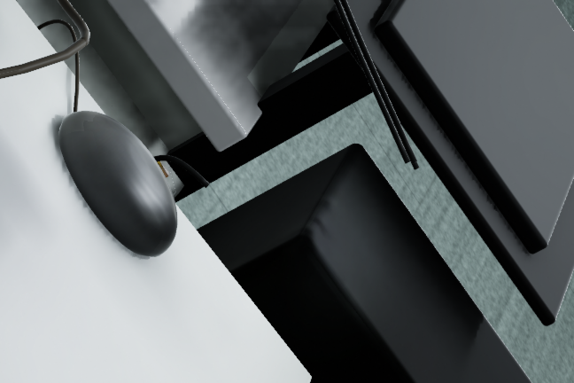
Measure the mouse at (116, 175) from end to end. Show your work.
Real span ≈ 10.9 cm
Edges: (74, 111), (166, 249)
Span in the image = sqrt((166 - 74)^2 + (249 - 111)^2) = 166 px
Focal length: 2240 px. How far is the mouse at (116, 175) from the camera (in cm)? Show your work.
Distance = focal length * real span / span in the image = 2240 * 10.9 / 166 = 147.1 cm
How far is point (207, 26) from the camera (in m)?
1.855
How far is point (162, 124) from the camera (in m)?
1.916
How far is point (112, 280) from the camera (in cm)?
143.7
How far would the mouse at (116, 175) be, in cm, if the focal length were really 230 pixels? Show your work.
Distance = focal length * real span / span in the image = 230 * 10.9 / 166 = 15.1 cm
